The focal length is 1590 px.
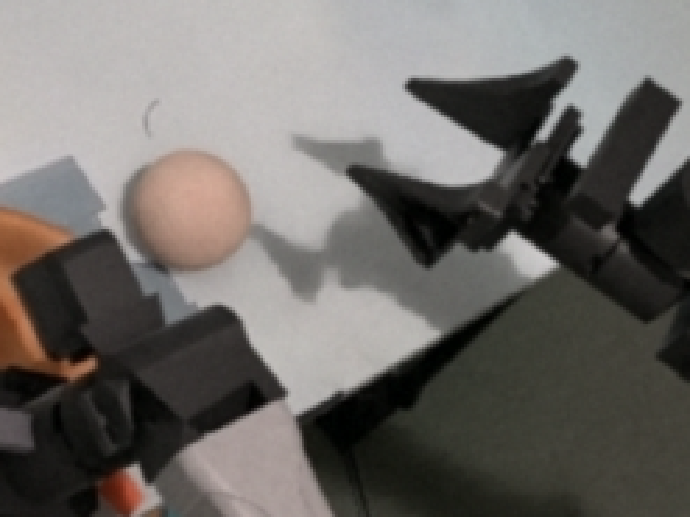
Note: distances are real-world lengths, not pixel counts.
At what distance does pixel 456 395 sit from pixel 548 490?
0.573 feet

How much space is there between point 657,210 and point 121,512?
1.298 feet

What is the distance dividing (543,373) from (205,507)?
58.80 inches

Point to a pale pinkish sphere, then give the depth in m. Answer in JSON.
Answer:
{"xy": [199, 210], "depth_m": 1.118}

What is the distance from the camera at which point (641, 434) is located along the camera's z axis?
2.23 metres

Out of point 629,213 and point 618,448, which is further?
point 618,448

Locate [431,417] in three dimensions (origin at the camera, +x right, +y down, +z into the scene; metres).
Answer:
(0.115, 0.211, 2.121)

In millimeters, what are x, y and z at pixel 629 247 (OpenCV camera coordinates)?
(171, -7, 960)

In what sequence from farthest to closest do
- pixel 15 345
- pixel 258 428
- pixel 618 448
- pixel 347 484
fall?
1. pixel 618 448
2. pixel 347 484
3. pixel 15 345
4. pixel 258 428

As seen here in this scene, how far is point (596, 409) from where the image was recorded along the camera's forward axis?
2225mm

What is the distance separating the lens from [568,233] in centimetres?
96.1

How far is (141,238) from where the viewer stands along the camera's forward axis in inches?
45.32

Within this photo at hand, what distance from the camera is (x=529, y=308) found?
89.01 inches

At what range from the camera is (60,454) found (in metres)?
0.86

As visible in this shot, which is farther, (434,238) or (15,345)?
(15,345)

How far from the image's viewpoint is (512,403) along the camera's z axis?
2.18 metres

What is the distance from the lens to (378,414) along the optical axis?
2.09 metres
